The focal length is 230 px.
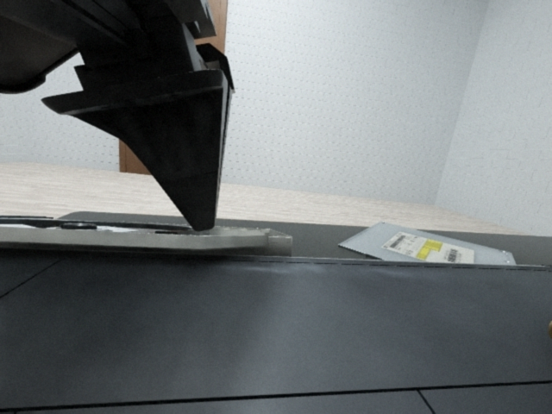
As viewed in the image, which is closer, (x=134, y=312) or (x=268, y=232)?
(x=134, y=312)

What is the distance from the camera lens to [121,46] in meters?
0.068

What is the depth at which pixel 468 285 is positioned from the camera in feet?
0.298

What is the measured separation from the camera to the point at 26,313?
0.185ft

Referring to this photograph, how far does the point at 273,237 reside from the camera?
0.108 metres

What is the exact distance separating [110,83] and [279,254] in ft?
0.291

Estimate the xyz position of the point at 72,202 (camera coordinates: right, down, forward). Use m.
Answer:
(-1.054, -0.024, 1.214)

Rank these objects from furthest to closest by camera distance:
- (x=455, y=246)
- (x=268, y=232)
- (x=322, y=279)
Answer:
(x=455, y=246)
(x=268, y=232)
(x=322, y=279)

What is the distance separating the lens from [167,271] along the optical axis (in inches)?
3.15

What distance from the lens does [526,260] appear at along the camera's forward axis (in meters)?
0.235

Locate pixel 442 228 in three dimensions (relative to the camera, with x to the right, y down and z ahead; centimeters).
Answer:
(117.4, 14.9, 165.3)

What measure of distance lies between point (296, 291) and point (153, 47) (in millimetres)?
89

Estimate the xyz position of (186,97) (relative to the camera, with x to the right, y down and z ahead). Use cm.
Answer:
(-3.4, -4.2, 9.0)

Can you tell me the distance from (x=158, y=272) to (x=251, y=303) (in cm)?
3.5

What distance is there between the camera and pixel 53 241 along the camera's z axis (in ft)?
0.251

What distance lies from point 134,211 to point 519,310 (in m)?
1.360

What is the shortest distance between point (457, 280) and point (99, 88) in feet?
0.479

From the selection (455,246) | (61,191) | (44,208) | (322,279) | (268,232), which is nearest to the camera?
(322,279)

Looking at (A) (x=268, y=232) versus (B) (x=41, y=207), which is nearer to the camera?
(A) (x=268, y=232)

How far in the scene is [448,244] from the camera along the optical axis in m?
0.249

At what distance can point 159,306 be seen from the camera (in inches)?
2.48

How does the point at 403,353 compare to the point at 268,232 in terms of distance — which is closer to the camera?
the point at 403,353

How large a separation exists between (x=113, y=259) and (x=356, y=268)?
0.301 ft
